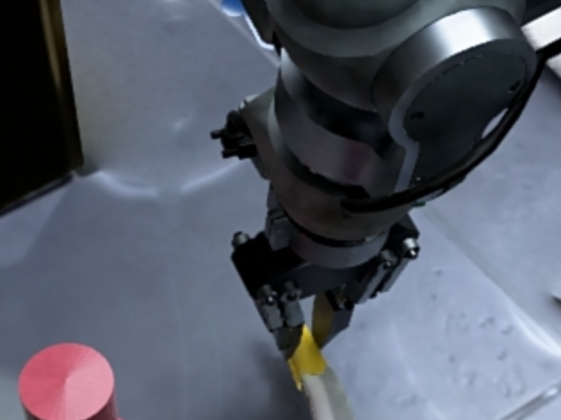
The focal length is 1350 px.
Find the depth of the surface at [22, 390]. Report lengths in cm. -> 53.0 centimetres
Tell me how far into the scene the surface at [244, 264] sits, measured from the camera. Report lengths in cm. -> 65.8 centimetres
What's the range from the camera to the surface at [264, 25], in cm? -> 59.6 centimetres
